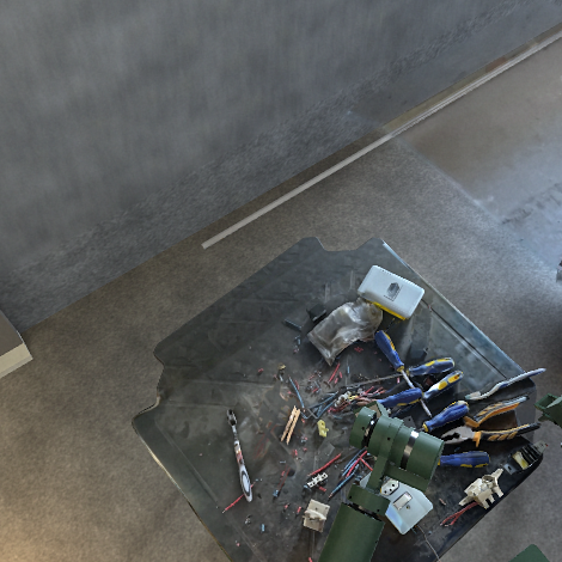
In this image, the depth of the yellow box at pixel (x=401, y=291) is roughly 1.54m.
Measured from the camera, the closer of the spot at (x=22, y=282) and the spot at (x=18, y=79) is the spot at (x=18, y=79).
In camera coordinates, the spot at (x=383, y=24) has a depth of 2.28m.
